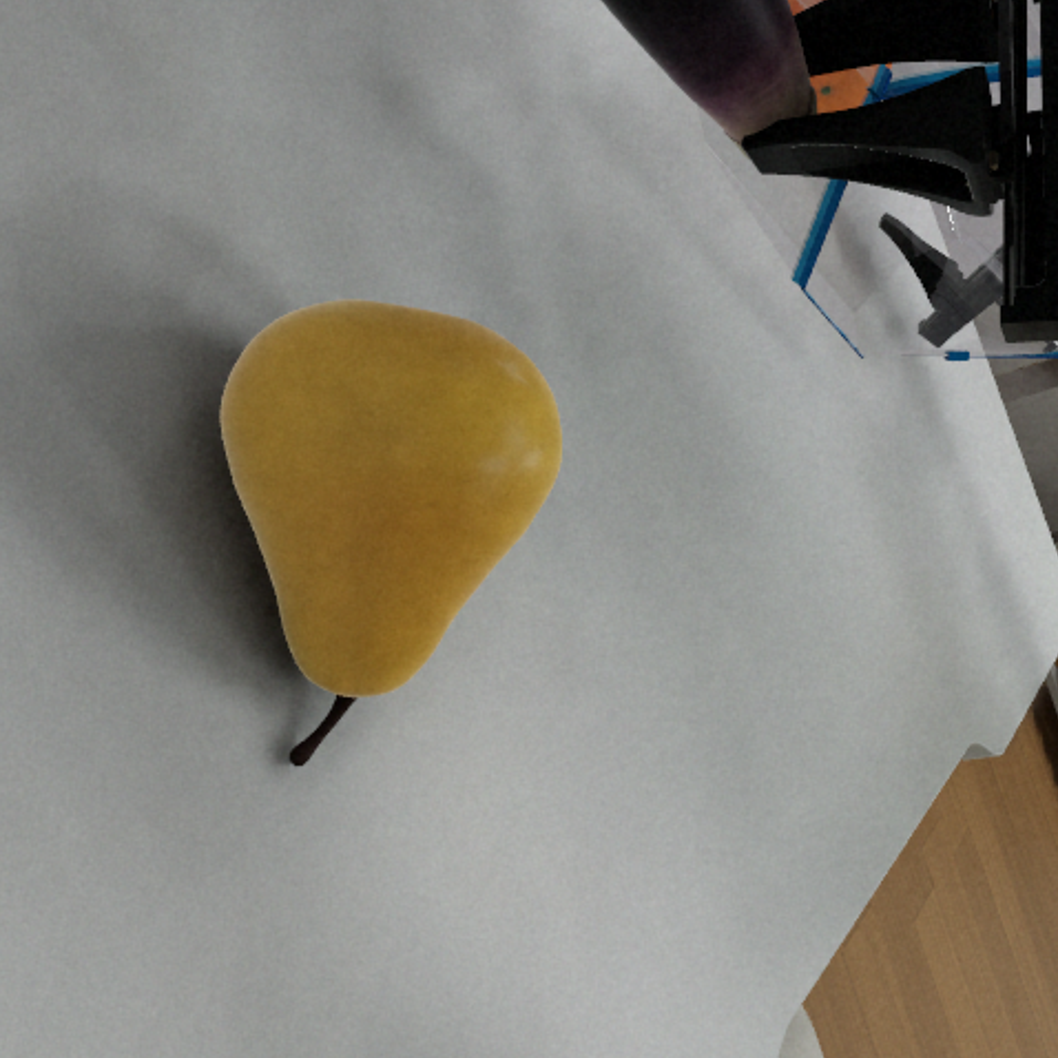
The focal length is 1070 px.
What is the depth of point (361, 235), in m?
0.32
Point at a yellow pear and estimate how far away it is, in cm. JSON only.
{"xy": [377, 415], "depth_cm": 20.4}
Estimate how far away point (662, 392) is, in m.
0.44
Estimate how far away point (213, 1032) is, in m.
0.20
